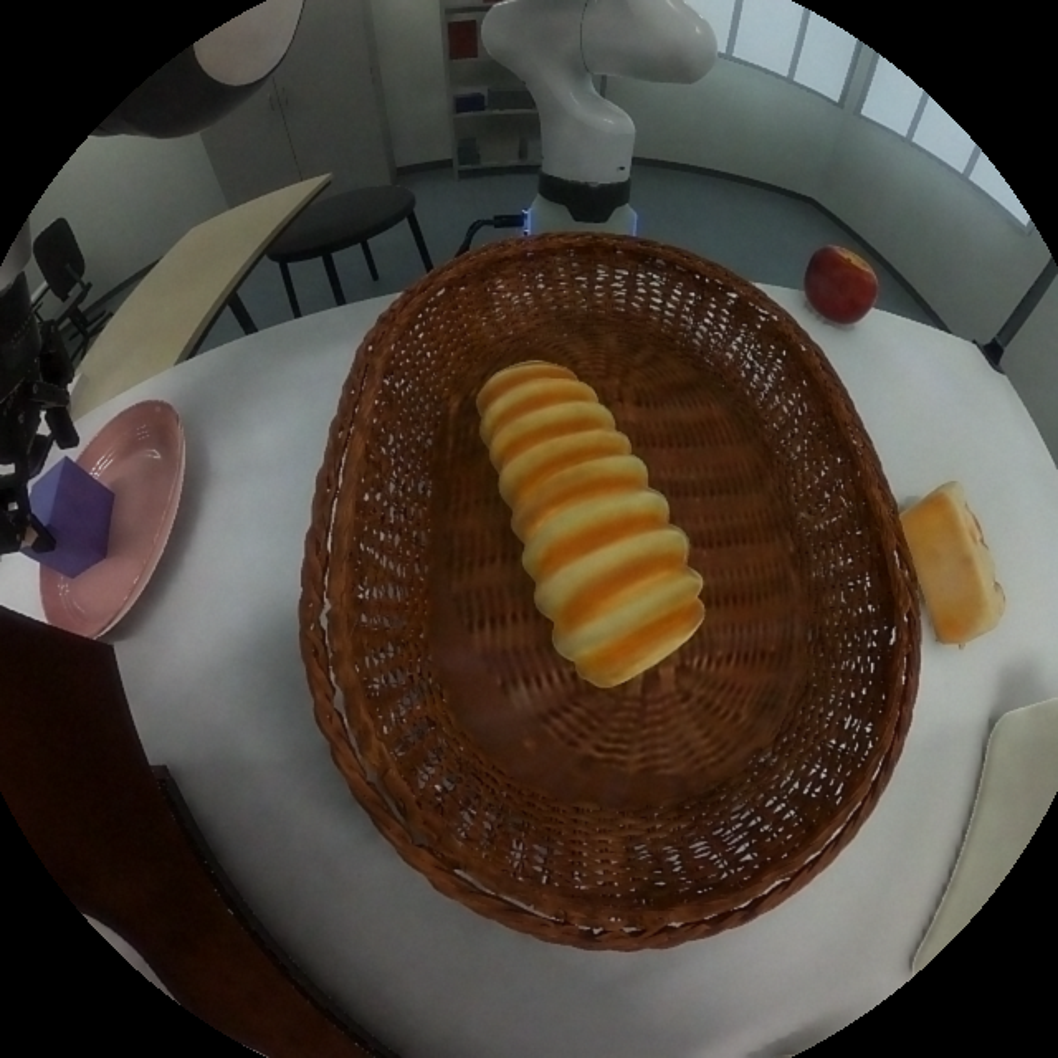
- How wide does the striped bread roll at [567, 481] measure?
a. 5.5 cm
b. 3.6 cm
- a
- dist the pink plate at [156, 443] to the red apple at [838, 291]?
a. 32.9 cm
b. 60.9 cm
- b
- Work out which of the stool at [349, 223] and the pink plate at [156, 443] is closer to the camera.
a. the pink plate
b. the stool
- a
- Depth to the red apple at [838, 291], please.
a. 13.2 cm
b. 25.4 cm
- b
